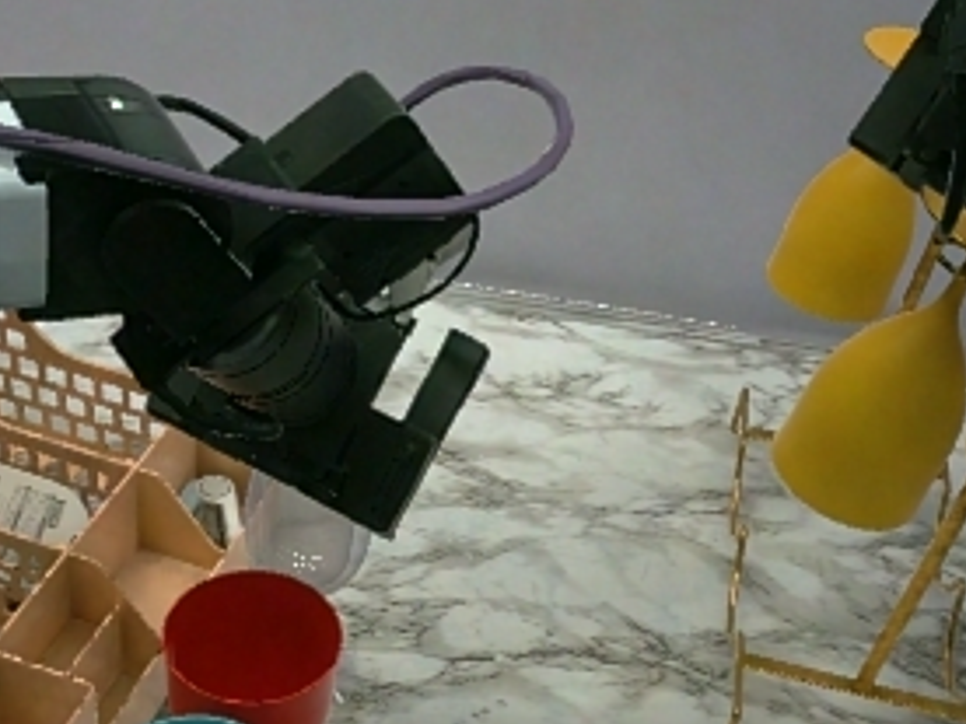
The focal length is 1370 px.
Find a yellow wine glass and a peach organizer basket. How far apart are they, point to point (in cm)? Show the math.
Yellow wine glass: at (834, 229), depth ≈ 86.2 cm
Peach organizer basket: at (75, 648), depth ≈ 79.1 cm
Offset across the image ≈ 52.3 cm
Depth offset = 86.2 - 79.1 = 7.1 cm
Distance = √(offset across the image² + depth offset²) = √(52.3² + 7.1²) = 52.8 cm
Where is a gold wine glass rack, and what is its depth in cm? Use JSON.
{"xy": [922, 571], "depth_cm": 75.9}
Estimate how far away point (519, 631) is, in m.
0.894
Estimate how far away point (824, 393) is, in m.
0.689
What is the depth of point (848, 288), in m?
0.878
